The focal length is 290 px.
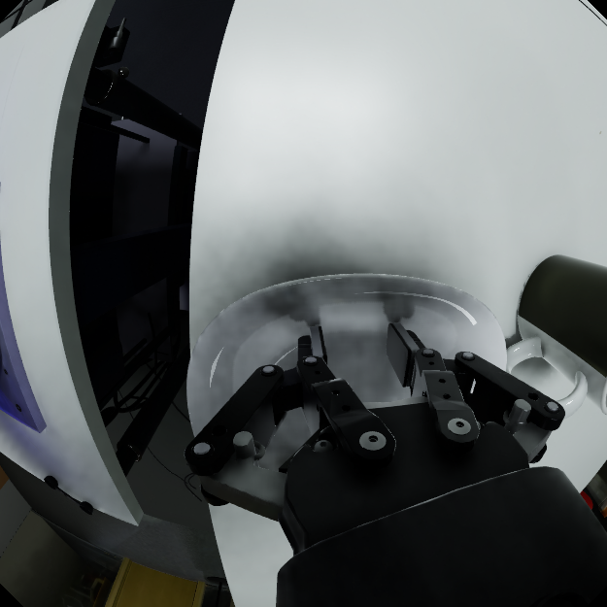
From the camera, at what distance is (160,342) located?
0.589 m

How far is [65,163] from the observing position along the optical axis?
141 mm

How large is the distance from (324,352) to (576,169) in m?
0.251

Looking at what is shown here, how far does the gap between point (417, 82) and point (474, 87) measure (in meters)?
0.044

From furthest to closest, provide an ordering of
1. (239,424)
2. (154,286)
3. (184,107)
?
(184,107)
(154,286)
(239,424)

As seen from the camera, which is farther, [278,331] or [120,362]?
[120,362]

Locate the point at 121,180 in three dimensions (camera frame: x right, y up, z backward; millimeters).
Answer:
(-433, 293, -540)

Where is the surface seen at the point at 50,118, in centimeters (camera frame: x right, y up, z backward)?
(-18.0, 13.1, -11.4)

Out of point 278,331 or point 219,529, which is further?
point 219,529

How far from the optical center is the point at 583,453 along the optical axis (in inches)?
10.01

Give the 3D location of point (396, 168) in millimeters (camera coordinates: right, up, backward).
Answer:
(55, 79, -149)

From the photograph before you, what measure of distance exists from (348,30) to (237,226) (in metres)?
0.148

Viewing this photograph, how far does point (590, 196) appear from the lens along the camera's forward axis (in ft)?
0.470

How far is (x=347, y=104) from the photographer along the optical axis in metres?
0.137

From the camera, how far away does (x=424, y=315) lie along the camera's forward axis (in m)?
0.147

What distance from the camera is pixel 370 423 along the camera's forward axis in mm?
73

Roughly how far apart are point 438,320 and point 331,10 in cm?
20.9

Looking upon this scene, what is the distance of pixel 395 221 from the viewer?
0.523 feet

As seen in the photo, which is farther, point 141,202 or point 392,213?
point 141,202

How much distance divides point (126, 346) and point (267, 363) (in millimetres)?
688

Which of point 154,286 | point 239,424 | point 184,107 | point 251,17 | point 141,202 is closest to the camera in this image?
point 239,424

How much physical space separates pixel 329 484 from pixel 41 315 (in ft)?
0.794

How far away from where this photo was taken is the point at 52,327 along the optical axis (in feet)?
0.539
